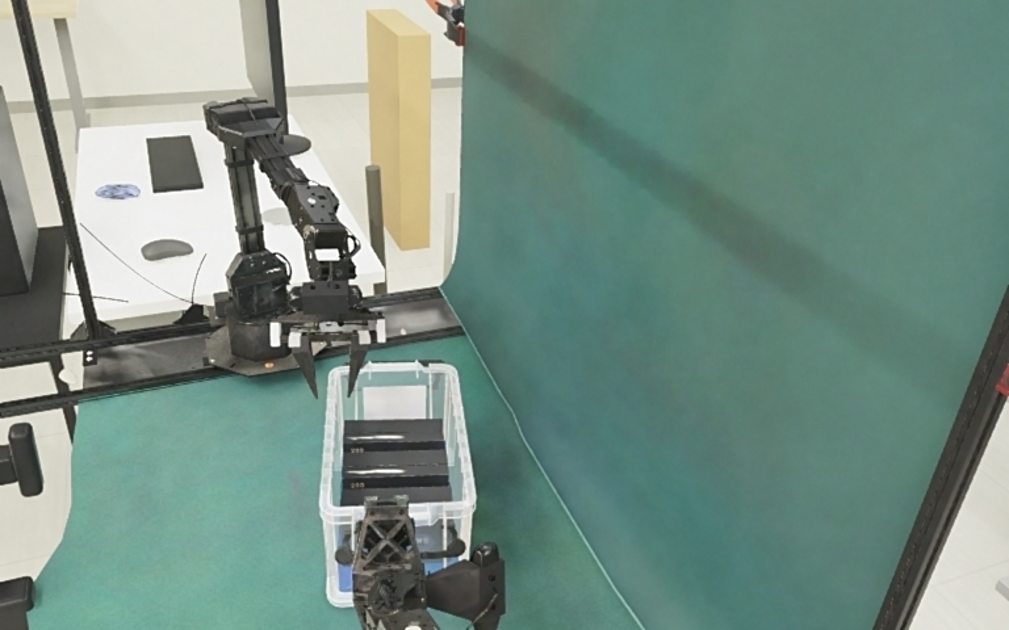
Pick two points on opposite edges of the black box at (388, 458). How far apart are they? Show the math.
Physical size ≈ 14.2 cm
Endpoints: (343, 460), (447, 456)
Size in pixels = √((447 − 343)² + (460 − 456)²) = 104 px
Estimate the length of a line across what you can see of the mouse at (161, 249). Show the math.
Physical size ≈ 10.8 cm
Endpoints: (140, 253), (190, 244)
Size in pixels = √((190 − 140)² + (253 − 244)²) = 51 px
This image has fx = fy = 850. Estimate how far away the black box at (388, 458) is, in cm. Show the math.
Distance = focal length × physical size / size in pixels = 850 × 14.2 / 104 = 116.1 cm
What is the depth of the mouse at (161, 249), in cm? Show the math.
Distance = focal length × physical size / size in pixels = 850 × 10.8 / 51 = 180.0 cm
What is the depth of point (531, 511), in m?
1.244
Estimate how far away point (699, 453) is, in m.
1.004
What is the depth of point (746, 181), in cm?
85.0
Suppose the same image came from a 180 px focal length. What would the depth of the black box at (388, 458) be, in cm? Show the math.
Distance = focal length × physical size / size in pixels = 180 × 14.2 / 104 = 24.6 cm
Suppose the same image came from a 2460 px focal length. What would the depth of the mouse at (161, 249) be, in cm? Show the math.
Distance = focal length × physical size / size in pixels = 2460 × 10.8 / 51 = 520.9 cm
